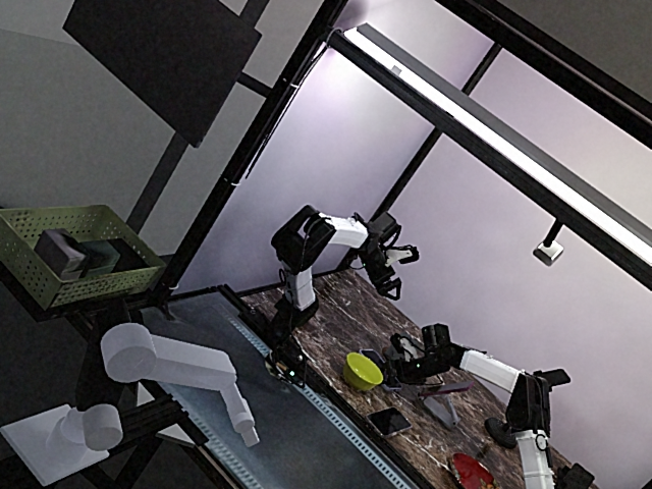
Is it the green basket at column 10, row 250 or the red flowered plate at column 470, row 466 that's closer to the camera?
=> The green basket, I think.
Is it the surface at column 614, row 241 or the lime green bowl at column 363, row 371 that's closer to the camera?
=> The surface at column 614, row 241, I think.
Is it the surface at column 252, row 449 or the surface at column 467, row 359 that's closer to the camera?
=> The surface at column 252, row 449, I think.
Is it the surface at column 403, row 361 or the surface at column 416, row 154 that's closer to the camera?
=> The surface at column 403, row 361, I think.
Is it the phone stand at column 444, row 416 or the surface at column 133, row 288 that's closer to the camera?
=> The surface at column 133, row 288, I think.
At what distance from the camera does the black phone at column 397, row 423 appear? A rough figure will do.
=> Depth: 1.8 metres.
